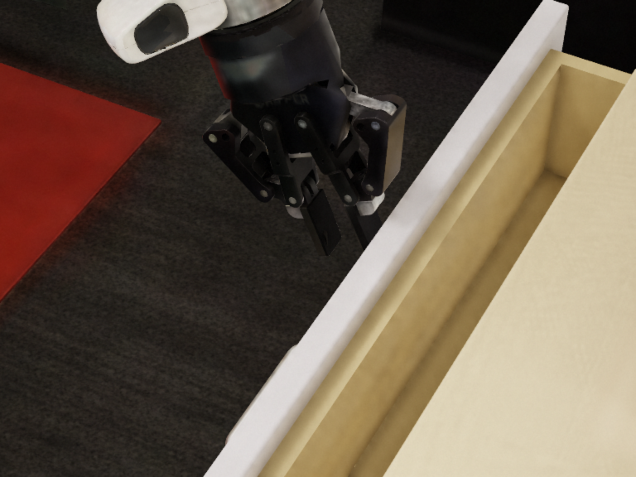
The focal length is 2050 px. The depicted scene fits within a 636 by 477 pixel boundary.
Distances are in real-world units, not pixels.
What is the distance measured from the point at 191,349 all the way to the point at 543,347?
125.4 cm

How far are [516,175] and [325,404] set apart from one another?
30.7 centimetres

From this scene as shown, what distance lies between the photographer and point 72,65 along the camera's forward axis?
2490 mm

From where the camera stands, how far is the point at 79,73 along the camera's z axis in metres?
2.479

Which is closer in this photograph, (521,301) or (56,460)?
(521,301)

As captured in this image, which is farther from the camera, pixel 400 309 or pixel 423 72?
pixel 423 72

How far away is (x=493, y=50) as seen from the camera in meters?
2.529

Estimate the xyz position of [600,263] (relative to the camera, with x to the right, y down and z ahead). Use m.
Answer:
(0.131, 0.012, 0.949)

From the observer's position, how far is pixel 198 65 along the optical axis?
2.503 m

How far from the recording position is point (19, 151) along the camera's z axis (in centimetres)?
235.4

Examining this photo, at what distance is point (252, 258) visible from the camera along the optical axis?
2247 mm

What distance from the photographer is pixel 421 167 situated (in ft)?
7.810

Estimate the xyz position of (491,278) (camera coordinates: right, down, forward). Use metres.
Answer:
(0.118, 0.027, 1.388)

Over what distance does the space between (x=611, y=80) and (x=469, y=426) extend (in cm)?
58.6

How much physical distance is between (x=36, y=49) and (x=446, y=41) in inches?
20.01

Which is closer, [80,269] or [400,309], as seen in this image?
[400,309]

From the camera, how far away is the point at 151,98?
244.9 centimetres

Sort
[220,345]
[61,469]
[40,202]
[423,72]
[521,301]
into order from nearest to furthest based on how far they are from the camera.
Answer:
[521,301], [61,469], [220,345], [40,202], [423,72]

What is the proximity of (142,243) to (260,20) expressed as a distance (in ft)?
3.620

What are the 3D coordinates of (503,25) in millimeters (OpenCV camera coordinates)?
(226, -261, 2499)

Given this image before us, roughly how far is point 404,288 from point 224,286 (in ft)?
3.240

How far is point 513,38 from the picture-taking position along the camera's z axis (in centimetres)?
250.5

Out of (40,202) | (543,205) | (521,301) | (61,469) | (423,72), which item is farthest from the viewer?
(423,72)
